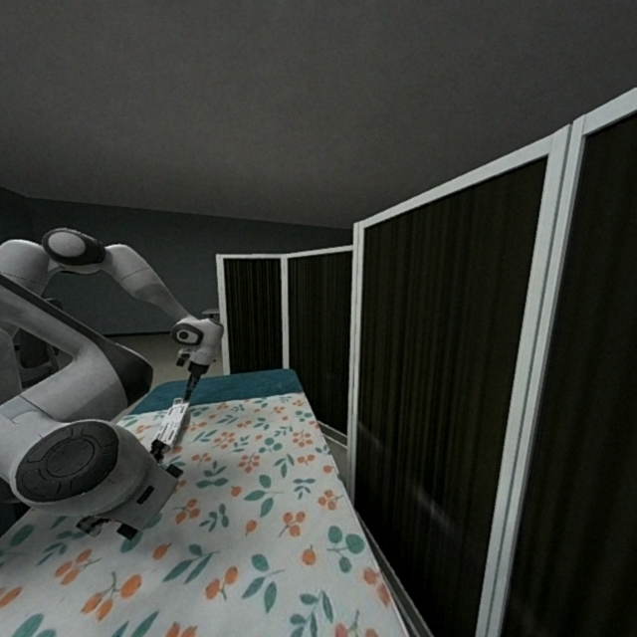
(1) Which lies at a shorter distance from the camera: the white stand at (x=180, y=406) or point (x=591, y=252)? Answer in a sentence.
Solution: Measured from the camera, the closer of the white stand at (x=180, y=406) and point (x=591, y=252) is point (x=591, y=252).
(2) Which lies at a shorter distance from the camera: point (x=409, y=349) or point (x=67, y=438)? Answer in a sentence.
Solution: Measured from the camera, the closer of point (x=409, y=349) and point (x=67, y=438) is point (x=67, y=438).
(3) Which lies at a shorter distance from the camera: point (x=248, y=496) or point (x=607, y=544)? Answer in a sentence.
Solution: Measured from the camera, the closer of point (x=248, y=496) and point (x=607, y=544) is point (x=607, y=544).
(4) Which lies at a shorter distance from the camera: point (x=217, y=567) or point (x=202, y=629)? Answer in a sentence.
Solution: Measured from the camera, the closer of point (x=217, y=567) and point (x=202, y=629) is point (x=202, y=629).
(5) Point (x=591, y=252) to the white stand at (x=180, y=406), how far? Roughly is fine. Answer in a sentence.
Solution: Point (x=591, y=252) and the white stand at (x=180, y=406) sit about 117 centimetres from each other.
(6) Give the 3D distance separating point (x=607, y=544) and point (x=217, y=567). Roughly is fine. Answer in a sentence.
Solution: The Euclidean distance from point (x=607, y=544) to point (x=217, y=567) measures 63 centimetres.
(7) Determine the distance from point (x=248, y=496) to point (x=67, y=438). Roughly is fine. Answer in a sentence.
Solution: The actual distance between point (x=248, y=496) and point (x=67, y=438) is close to 43 centimetres.
